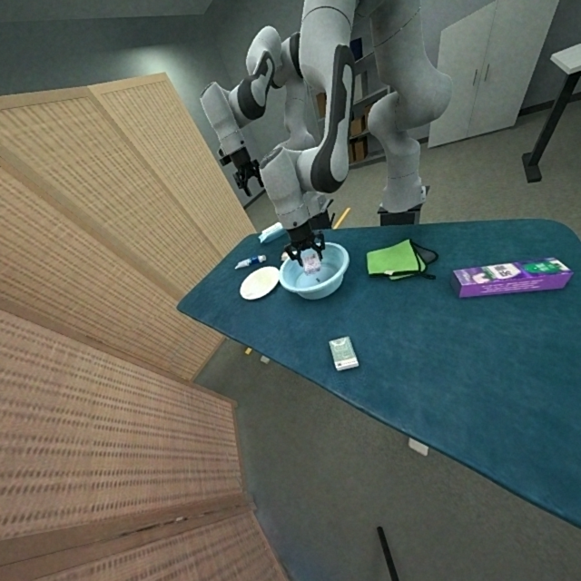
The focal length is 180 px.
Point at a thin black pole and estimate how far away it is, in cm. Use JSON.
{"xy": [384, 544], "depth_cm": 65.5}
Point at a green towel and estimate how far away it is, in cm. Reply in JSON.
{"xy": [407, 253], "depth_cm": 59.0}
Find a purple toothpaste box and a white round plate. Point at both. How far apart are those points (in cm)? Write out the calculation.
Purple toothpaste box: pixel (530, 278), depth: about 38.8 cm
White round plate: pixel (252, 286), depth: about 83.3 cm
Gap in the image plane: about 70.5 cm
Depth gap = 83.3 - 38.8 = 44.5 cm
Total distance = sqrt(gap in the image plane^2 + depth gap^2) = sqrt(70.5^2 + 44.5^2) = 83.4 cm
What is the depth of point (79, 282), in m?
0.92
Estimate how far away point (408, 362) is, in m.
0.40
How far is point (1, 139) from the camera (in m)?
0.71
